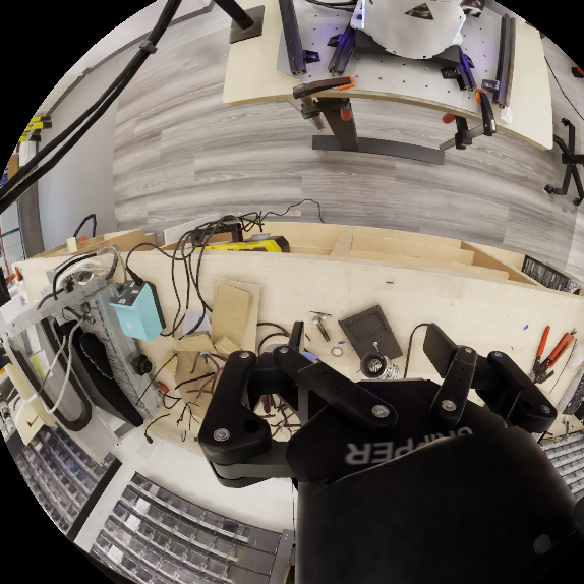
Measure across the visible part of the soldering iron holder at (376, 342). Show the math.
Physical size ~ 8.5 cm
Opposite edges: (357, 355), (395, 336)
Apparent size = sqrt((395 - 357)**2 + (355 - 336)**2) = 42 px
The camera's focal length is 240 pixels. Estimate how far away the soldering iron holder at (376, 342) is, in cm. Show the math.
Depth = focal length * physical size / apparent size = 240 * 8.5 / 42 = 48.6 cm
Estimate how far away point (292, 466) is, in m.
0.060
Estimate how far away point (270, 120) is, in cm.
104.6
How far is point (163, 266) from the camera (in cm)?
46.8
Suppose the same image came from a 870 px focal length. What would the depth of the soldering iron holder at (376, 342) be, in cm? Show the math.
Depth = focal length * physical size / apparent size = 870 * 8.5 / 42 = 176.1 cm
